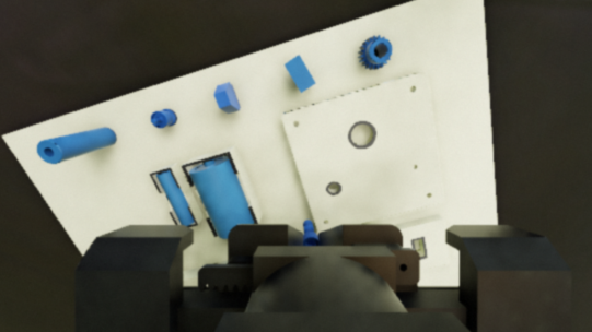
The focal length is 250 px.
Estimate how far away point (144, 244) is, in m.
0.094
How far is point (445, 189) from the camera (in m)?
0.217
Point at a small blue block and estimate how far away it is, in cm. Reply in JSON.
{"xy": [223, 98], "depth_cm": 16.7}
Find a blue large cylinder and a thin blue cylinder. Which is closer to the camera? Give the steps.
Blue large cylinder: at (210, 178), depth ≈ 17.9 cm
Thin blue cylinder: at (178, 198), depth ≈ 20.5 cm
Comparison: 17.9 < 20.5
Closer: blue large cylinder
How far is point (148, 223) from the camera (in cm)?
22.7
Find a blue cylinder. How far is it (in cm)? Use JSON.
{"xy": [55, 155], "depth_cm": 15.6}
